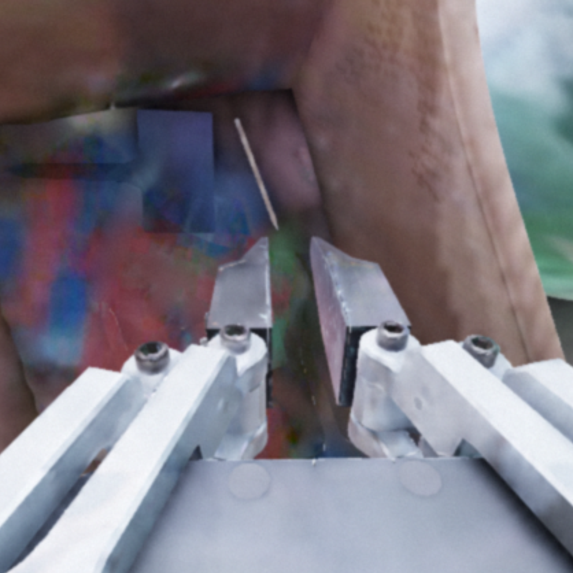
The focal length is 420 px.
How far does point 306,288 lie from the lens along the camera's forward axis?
0.812 ft

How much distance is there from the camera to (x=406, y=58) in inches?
5.06

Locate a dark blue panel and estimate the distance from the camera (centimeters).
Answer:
[176, 143], 22.1 centimeters

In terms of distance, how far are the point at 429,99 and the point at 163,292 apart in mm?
164

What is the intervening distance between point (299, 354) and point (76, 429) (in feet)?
0.668

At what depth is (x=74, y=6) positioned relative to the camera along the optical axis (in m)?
0.156

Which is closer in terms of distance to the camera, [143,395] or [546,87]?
[143,395]

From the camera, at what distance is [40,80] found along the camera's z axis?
0.614 feet

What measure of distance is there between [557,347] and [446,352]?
0.086 meters

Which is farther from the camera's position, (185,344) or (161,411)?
(185,344)

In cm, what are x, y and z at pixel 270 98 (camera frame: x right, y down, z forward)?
(-0.9, -10.1, 23.3)

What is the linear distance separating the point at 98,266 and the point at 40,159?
60 mm

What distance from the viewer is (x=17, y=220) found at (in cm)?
21.6

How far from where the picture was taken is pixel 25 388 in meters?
0.217

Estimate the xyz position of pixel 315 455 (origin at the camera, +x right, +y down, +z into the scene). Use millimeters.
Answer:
(17, 99, 239)

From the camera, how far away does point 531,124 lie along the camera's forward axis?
16.8cm

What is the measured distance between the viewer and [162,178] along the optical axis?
22.3cm
